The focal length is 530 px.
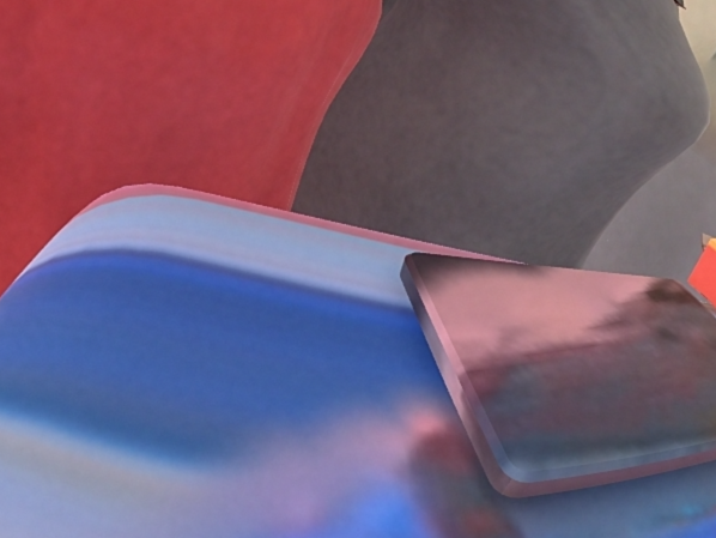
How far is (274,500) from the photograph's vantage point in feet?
0.370

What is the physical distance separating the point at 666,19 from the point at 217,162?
0.404 m

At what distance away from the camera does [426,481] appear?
0.125 meters

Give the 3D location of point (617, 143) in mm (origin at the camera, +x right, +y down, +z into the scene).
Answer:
(220, -107, 403)

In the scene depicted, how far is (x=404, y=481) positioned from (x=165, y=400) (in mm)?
63

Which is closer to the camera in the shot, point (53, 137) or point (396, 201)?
point (53, 137)

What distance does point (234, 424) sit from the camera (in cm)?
12.8

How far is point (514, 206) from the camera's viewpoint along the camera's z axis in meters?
0.476

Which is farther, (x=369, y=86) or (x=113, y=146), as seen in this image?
(x=369, y=86)

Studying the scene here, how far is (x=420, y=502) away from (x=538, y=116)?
1.301 feet

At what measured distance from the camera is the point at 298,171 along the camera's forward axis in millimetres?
541

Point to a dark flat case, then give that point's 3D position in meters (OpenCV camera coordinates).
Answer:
(600,364), at (0.078, 0.032, 0.157)

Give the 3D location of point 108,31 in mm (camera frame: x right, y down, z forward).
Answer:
(-148, -130, 260)

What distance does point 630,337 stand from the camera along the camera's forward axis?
0.570 feet

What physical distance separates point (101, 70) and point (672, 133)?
0.452 meters

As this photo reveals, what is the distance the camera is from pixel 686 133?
0.409m

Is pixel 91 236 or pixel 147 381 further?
pixel 91 236

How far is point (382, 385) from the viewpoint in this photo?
150 millimetres
